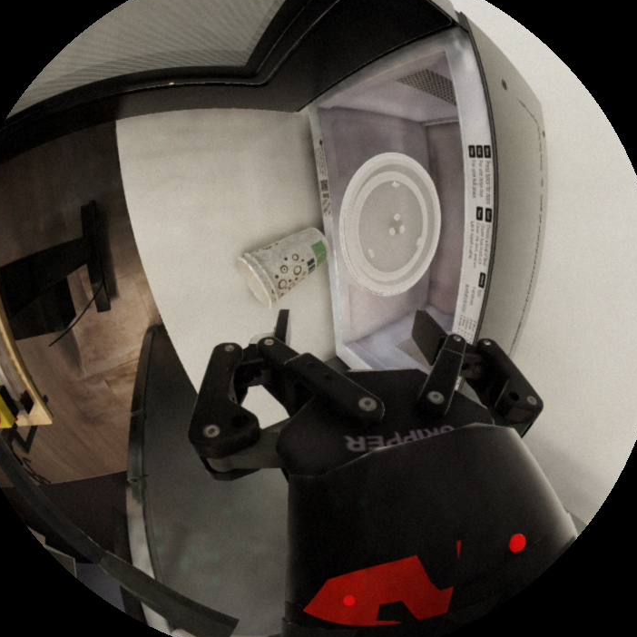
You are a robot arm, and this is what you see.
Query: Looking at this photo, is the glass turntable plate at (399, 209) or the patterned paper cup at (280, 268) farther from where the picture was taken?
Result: Between the patterned paper cup at (280, 268) and the glass turntable plate at (399, 209), the one that lies farther from the camera is the glass turntable plate.
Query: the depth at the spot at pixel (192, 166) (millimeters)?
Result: The distance between the lens and the spot at pixel (192, 166) is 264 millimeters.
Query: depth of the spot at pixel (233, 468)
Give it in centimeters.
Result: From the viewpoint of this photo, the spot at pixel (233, 468) is 7.1 centimeters away.
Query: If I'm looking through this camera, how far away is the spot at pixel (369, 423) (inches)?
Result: The depth of the spot at pixel (369, 423) is 2.8 inches.
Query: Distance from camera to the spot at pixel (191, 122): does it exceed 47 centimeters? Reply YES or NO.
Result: NO
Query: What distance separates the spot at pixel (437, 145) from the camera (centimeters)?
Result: Relative to the camera, the spot at pixel (437, 145) sits at a depth of 37.4 centimeters.
